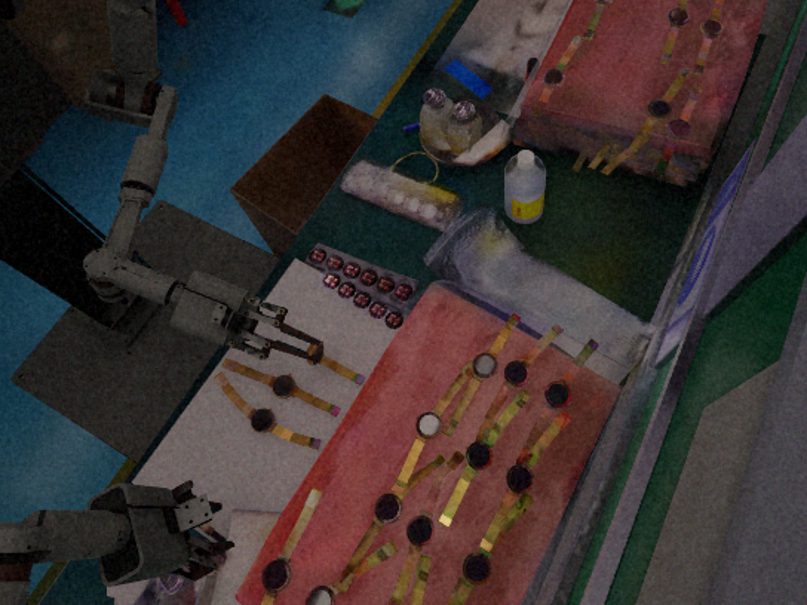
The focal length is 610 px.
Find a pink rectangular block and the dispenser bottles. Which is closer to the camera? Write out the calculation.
Pink rectangular block: pixel (425, 372), depth ≈ 94.0 cm
Dispenser bottles: pixel (444, 129), depth ≈ 113.3 cm
Compare the depths: 94.0 < 113.3
Answer: pink rectangular block
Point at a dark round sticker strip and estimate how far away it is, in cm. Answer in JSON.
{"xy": [367, 301], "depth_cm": 106.5}
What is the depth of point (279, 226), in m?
1.38
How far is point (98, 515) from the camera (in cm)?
55.0
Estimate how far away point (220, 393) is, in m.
1.01
